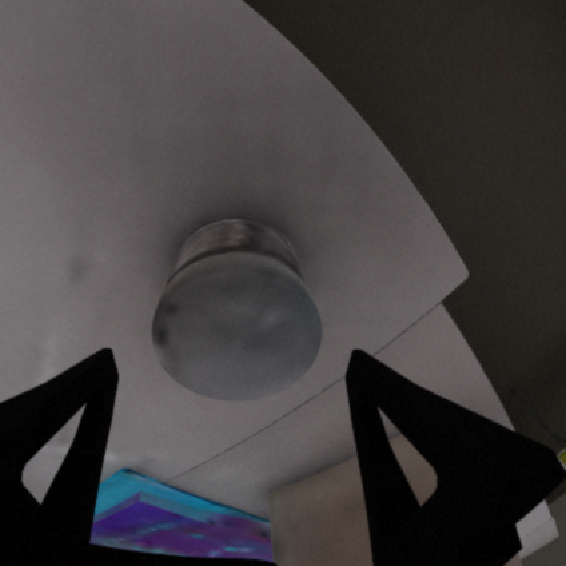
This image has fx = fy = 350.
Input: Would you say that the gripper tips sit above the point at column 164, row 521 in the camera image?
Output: Yes.
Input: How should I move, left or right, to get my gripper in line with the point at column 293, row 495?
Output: Right.
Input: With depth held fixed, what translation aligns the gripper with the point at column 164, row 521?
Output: Left 6.6 cm, down 26.0 cm.
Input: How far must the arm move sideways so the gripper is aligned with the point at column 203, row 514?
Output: Left 2.8 cm.
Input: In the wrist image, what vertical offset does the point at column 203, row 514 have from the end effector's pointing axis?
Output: Down 25.3 cm.
